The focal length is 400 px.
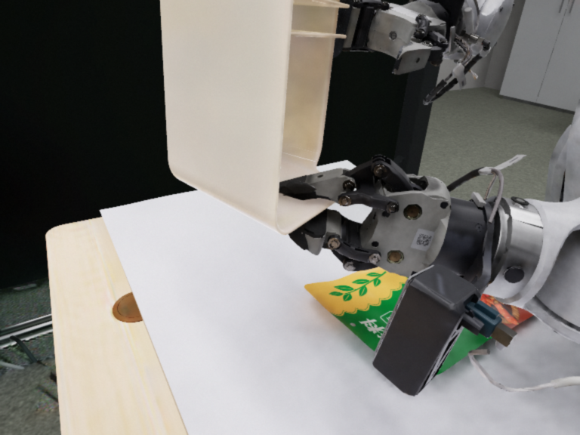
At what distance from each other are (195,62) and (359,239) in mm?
171

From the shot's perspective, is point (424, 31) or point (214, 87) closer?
point (214, 87)

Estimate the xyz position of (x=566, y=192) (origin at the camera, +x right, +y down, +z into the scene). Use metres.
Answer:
(0.365, -0.033, 0.530)

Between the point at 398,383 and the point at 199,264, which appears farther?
the point at 199,264

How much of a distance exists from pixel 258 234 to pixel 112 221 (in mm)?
231

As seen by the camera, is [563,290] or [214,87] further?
[563,290]

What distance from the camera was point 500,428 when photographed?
340 millimetres

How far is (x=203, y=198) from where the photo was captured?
0.702 meters

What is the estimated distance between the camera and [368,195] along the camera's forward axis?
0.911 feet

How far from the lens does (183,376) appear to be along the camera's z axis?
37.6 cm

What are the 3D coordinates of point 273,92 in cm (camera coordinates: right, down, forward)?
(-0.9, -6.6, 21.1)

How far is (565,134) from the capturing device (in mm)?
566

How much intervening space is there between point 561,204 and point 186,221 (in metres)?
0.495

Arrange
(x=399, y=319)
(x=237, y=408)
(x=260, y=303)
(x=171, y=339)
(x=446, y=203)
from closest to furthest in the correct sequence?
1. (x=399, y=319)
2. (x=446, y=203)
3. (x=237, y=408)
4. (x=171, y=339)
5. (x=260, y=303)

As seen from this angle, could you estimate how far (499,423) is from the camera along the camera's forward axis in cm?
34.5

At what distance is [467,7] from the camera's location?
1.396 feet

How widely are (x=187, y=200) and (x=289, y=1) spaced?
1.764 feet

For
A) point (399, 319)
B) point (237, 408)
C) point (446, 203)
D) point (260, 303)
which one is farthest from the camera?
point (260, 303)

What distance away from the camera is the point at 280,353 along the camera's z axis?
1.324 feet

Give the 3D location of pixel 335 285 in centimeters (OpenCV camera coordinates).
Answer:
(5.5, 8.2, 48.5)

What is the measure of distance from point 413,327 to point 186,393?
9.44 inches

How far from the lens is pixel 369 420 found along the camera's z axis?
0.343m

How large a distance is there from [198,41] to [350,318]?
12.02 inches
